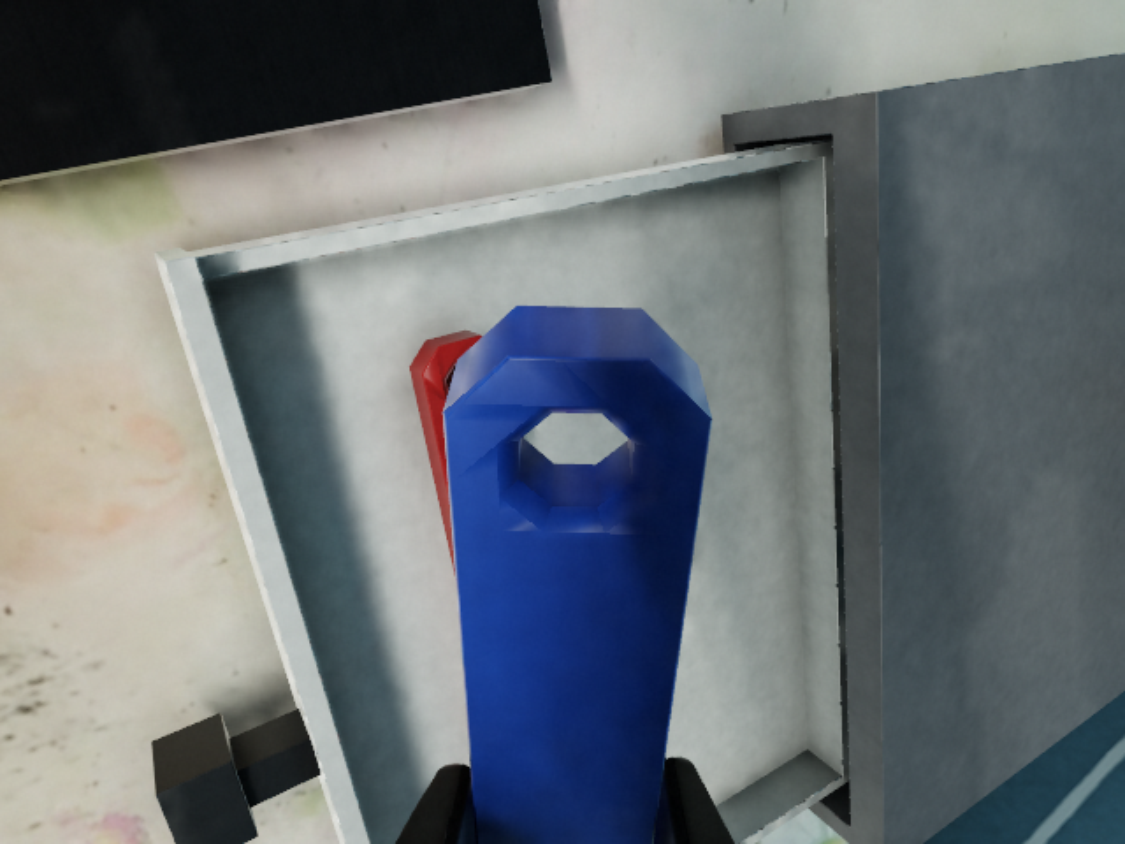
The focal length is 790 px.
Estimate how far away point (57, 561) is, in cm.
16.2
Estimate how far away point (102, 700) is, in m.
0.173
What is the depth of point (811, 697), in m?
0.272
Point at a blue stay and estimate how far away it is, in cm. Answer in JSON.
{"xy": [556, 609], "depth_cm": 6.9}
